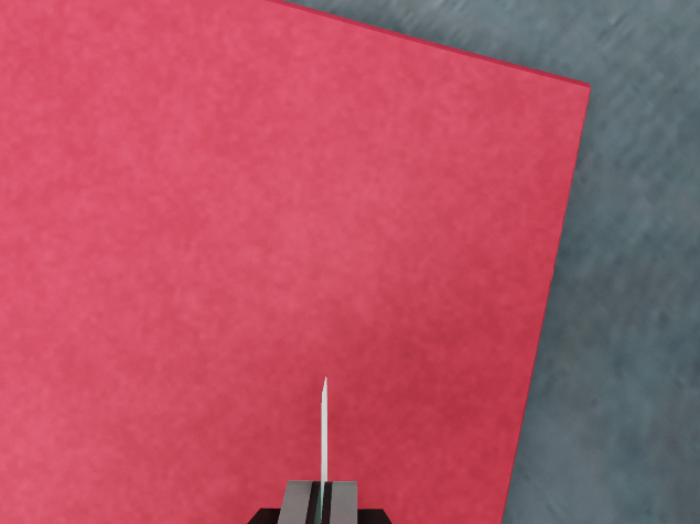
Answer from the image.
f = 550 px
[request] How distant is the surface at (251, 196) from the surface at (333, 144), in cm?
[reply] 2.5 centimeters.
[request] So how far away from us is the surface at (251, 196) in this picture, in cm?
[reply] 14.6 centimeters.
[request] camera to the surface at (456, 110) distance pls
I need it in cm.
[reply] 14.4 centimeters.
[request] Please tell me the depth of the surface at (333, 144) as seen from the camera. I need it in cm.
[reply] 14.5 centimeters.
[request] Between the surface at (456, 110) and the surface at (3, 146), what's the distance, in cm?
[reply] 11.9 centimeters.
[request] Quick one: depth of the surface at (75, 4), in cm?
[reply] 14.6 centimeters.
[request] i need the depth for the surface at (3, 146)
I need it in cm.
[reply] 14.7 centimeters.
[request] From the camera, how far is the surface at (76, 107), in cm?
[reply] 14.6 centimeters.
